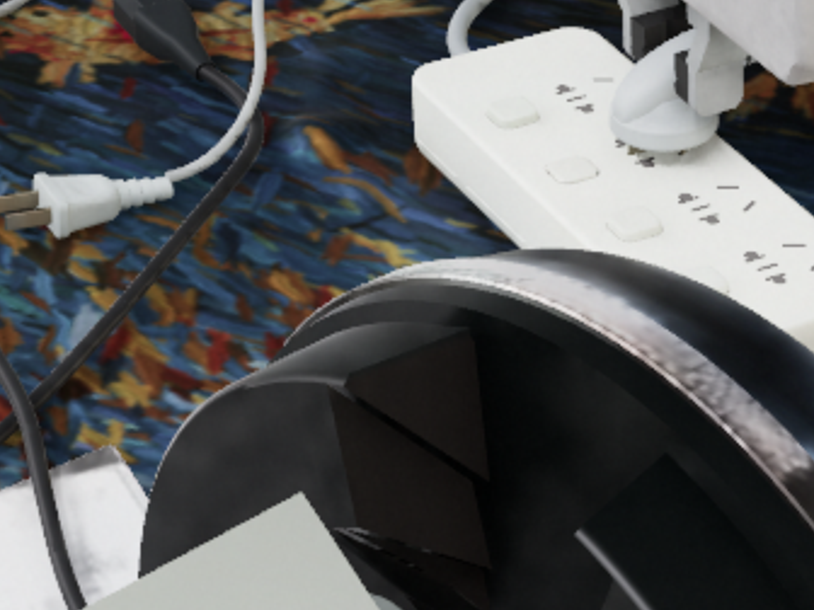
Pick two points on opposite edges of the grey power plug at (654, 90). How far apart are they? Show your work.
Actual span ~ 3.3 cm
Endpoints: (645, 56), (672, 152)
Apparent span = sqrt((672 - 645)**2 + (152 - 56)**2) = 100 px
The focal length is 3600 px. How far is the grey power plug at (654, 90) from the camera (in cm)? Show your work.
Distance = focal length * actual span / apparent span = 3600 * 3.3 / 100 = 118.8 cm
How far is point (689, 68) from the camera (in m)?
1.161
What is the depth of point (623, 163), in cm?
118.8
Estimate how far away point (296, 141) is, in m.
1.245
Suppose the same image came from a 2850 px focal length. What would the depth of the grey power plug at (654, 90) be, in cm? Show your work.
Distance = focal length * actual span / apparent span = 2850 * 3.3 / 100 = 94.0 cm
